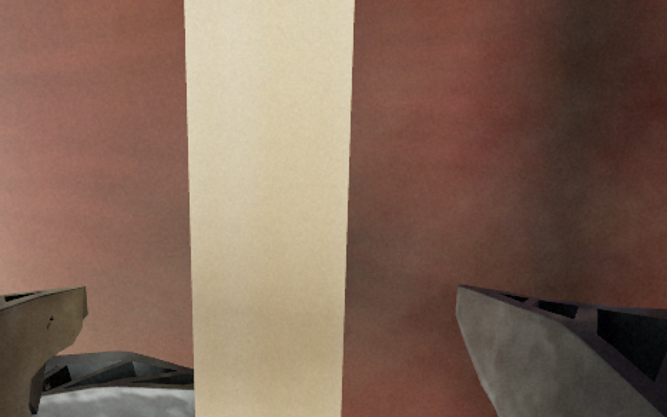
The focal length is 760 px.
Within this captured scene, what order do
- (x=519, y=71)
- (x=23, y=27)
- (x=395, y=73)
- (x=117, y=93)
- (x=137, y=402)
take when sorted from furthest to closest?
(x=23, y=27) > (x=117, y=93) > (x=395, y=73) > (x=519, y=71) > (x=137, y=402)

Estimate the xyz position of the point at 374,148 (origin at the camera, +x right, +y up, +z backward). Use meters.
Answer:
(0.015, 0.022, -0.288)

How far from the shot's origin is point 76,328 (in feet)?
0.337

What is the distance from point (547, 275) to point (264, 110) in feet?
0.585

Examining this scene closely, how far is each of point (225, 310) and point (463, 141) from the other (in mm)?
178

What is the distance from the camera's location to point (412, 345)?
29.1 centimetres

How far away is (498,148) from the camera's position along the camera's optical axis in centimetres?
25.2

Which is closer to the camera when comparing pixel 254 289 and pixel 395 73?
pixel 254 289

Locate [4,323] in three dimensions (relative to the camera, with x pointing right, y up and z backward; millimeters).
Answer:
(-36, -12, -81)

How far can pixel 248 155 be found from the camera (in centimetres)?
9.0

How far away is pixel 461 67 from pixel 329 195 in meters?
0.176

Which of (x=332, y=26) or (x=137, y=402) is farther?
(x=137, y=402)

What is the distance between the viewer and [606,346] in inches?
2.63

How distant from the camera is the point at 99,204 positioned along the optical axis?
0.438 m

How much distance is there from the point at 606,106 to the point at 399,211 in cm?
8.6

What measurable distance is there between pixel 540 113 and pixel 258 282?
0.548ft

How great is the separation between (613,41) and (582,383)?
0.573ft

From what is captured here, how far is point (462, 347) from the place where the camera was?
0.275 m

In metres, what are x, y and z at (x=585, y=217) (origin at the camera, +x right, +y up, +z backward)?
(0.076, -0.003, -0.235)

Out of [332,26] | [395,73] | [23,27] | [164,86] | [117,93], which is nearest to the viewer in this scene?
[332,26]

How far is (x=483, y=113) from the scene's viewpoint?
25.3 cm

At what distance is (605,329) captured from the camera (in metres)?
0.084

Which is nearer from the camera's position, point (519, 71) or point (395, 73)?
point (519, 71)
